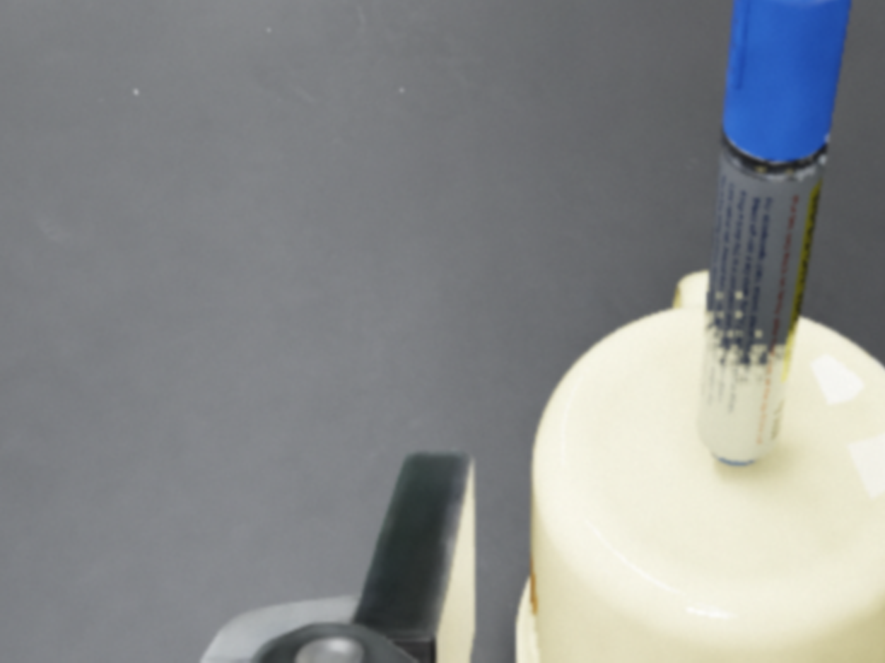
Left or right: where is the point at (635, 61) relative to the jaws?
Left.
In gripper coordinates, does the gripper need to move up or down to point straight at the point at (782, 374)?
Down.
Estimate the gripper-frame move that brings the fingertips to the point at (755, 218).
Left 0.3 cm; up 0.8 cm; forward 8.5 cm.
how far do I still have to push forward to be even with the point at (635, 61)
37.3 cm.
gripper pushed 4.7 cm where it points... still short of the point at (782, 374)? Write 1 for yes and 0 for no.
1
